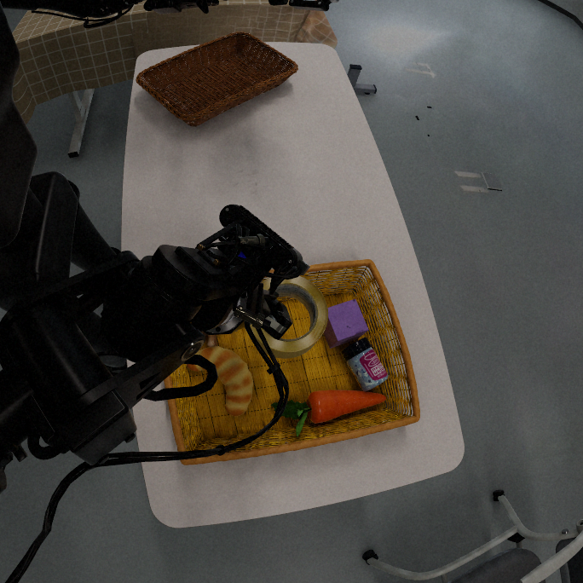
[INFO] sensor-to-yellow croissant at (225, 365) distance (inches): 22.7
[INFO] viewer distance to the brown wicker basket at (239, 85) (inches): 34.2
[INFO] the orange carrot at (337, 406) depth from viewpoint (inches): 22.4
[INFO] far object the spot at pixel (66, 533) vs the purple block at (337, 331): spot at pixel (66, 533)
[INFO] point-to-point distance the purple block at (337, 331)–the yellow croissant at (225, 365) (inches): 7.4
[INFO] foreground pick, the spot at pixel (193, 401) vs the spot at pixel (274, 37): spot at pixel (193, 401)
